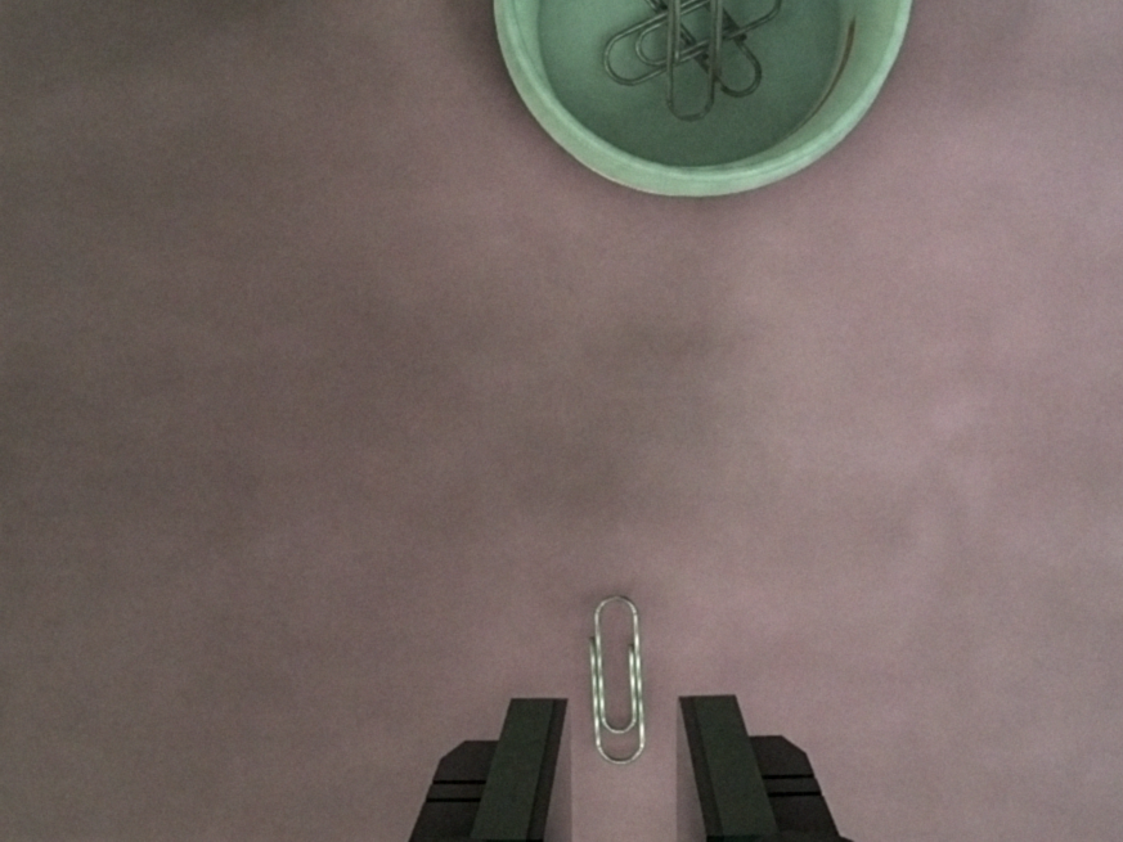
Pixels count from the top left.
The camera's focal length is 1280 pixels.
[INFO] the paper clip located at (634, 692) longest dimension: 2.7 centimeters
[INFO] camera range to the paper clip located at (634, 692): 19.8 centimeters
